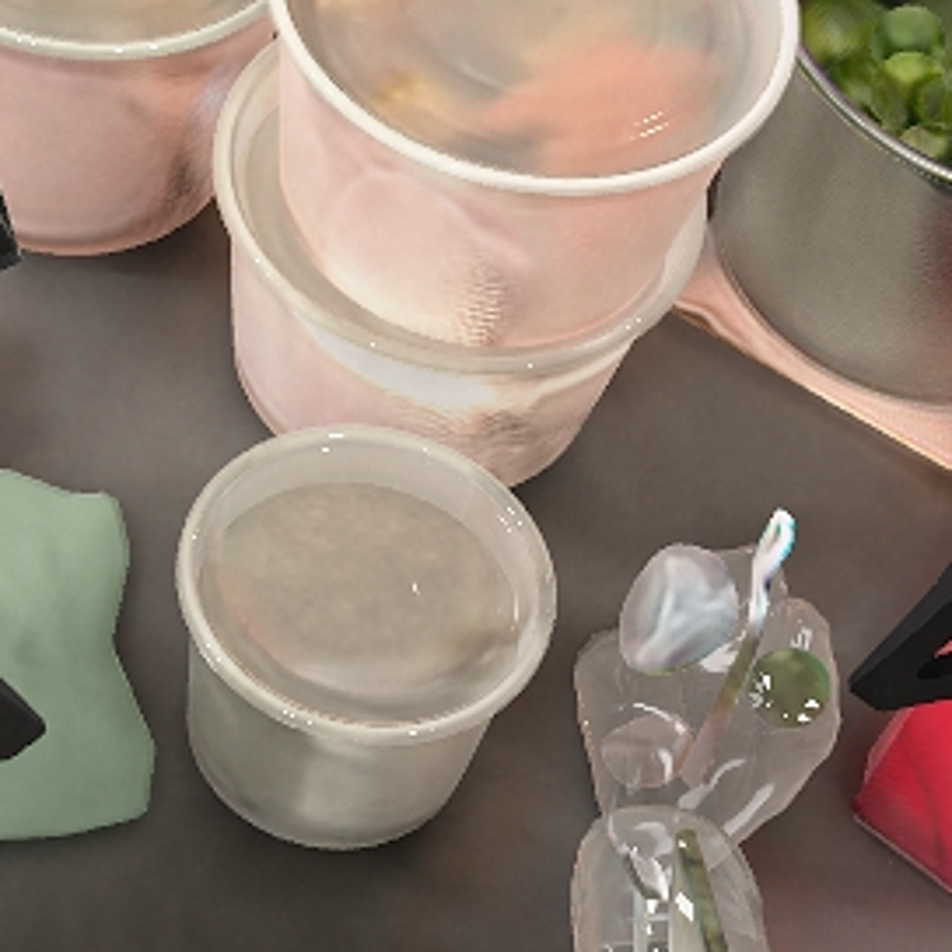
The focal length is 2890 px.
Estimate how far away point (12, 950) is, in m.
0.77
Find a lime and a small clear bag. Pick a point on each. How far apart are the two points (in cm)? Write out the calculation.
Lime: at (908, 99), depth ~ 91.0 cm
Small clear bag: at (736, 743), depth ~ 74.6 cm
Difference in the image plane ~ 21.7 cm
Depth difference = 91.0 - 74.6 = 16.4 cm
Straight-line distance = sqrt(difference in the image plane**2 + depth difference**2) = sqrt(21.7**2 + 16.4**2) = 27.2 cm
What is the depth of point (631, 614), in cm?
75.9
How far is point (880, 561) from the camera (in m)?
0.86
